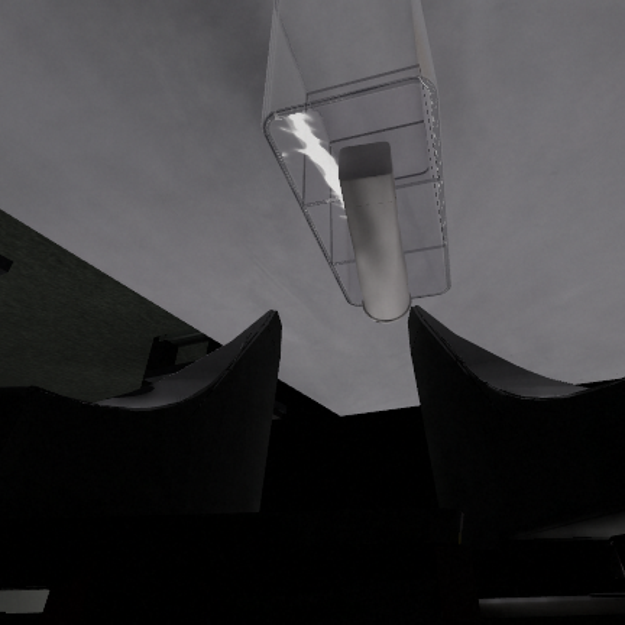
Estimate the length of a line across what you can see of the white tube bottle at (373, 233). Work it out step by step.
Actual size: about 1.9 cm
Edges: (351, 237), (400, 230)
Apparent size = sqrt((400 - 351)^2 + (237 - 230)^2) = 49 px
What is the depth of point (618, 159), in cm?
27.1
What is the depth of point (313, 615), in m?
0.029
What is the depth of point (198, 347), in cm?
193.4
